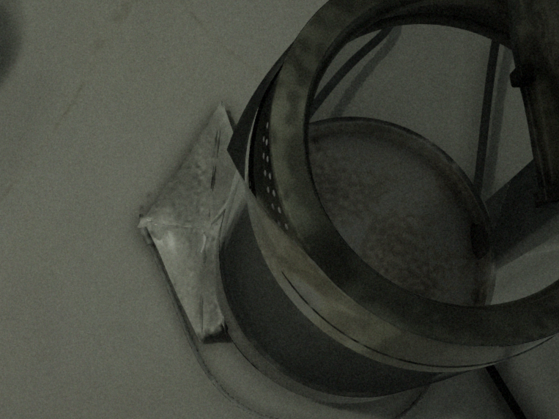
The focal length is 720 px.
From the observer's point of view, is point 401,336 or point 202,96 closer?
point 401,336

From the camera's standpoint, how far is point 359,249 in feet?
1.309

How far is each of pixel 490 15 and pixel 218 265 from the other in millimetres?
191

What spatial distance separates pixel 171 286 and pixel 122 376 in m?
0.060

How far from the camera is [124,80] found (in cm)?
47.0

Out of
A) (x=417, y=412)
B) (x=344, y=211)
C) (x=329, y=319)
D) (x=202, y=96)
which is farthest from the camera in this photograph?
(x=202, y=96)

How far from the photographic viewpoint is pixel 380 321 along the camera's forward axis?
207 millimetres

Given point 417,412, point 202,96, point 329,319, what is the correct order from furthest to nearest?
1. point 202,96
2. point 417,412
3. point 329,319

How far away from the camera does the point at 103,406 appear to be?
1.370 ft

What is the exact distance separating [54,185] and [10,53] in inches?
3.72

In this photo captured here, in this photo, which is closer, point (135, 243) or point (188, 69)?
point (135, 243)

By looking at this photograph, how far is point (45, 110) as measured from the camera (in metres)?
0.460

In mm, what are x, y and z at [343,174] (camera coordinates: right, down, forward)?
(36, -20, 408)

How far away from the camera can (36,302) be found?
1.408ft

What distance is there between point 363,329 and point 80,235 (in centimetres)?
26.7

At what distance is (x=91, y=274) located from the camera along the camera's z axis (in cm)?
43.6

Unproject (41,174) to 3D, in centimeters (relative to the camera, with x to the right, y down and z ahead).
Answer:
(-14.8, -2.2, 44.9)

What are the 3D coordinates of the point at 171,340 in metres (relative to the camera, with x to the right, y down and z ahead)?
(-0.064, 0.078, 0.431)

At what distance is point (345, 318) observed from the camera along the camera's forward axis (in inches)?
8.69

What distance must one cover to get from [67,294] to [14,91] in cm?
13.6

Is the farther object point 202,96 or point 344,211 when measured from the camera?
point 202,96

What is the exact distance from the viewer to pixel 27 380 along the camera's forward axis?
41.7cm

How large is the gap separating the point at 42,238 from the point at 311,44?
27.3cm
